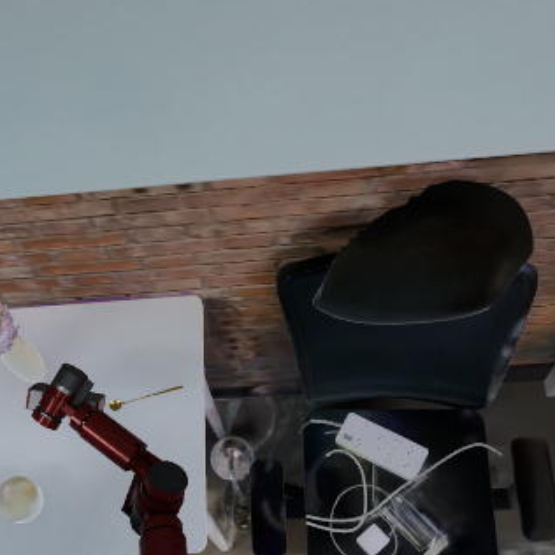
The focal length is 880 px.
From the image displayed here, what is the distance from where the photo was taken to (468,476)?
2186 mm

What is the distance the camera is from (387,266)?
1.63m

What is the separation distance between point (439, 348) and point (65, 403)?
0.87 m

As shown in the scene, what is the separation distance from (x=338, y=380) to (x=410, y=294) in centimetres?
55.5

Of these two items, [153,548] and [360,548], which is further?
[360,548]

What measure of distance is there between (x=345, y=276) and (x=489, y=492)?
0.85 m

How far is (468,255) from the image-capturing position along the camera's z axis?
1626 mm

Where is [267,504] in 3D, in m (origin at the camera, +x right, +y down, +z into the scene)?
(-0.022, 0.552, 2.106)

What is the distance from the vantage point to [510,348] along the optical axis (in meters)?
1.97

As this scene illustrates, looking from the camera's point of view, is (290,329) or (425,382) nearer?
(290,329)

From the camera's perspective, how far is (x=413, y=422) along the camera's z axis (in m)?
2.25

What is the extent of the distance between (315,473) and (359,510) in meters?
0.14

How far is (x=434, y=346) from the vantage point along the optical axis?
2.02 meters

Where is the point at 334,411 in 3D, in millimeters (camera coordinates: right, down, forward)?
(148, 349, 2280)

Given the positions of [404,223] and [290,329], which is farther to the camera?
[290,329]

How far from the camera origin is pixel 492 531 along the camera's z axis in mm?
2126

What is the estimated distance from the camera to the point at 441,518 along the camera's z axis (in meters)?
2.14
